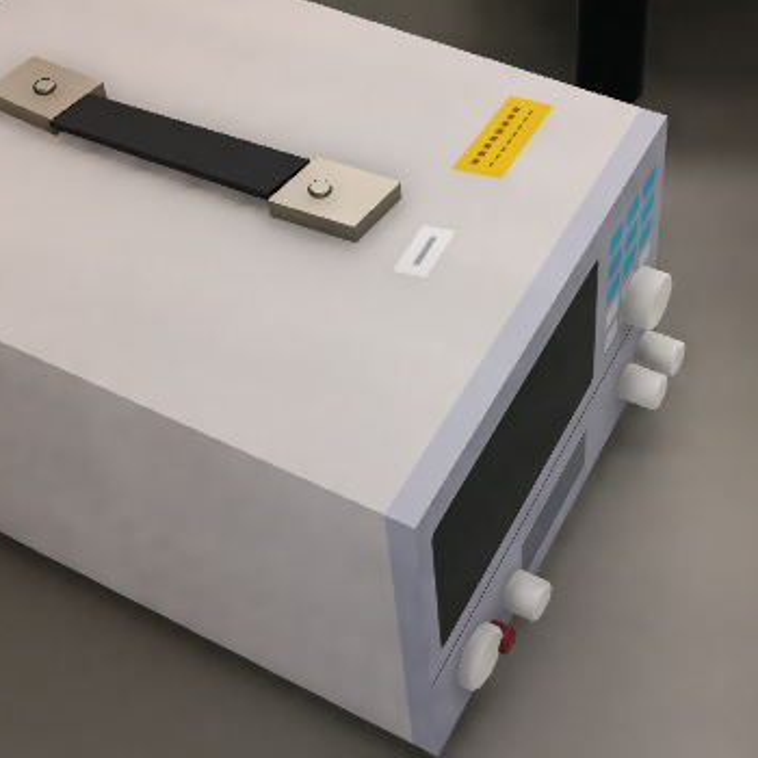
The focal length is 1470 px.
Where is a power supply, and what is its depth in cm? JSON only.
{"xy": [165, 278], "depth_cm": 57.5}
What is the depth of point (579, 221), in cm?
58.9
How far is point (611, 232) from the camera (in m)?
0.605
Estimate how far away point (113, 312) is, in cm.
56.3
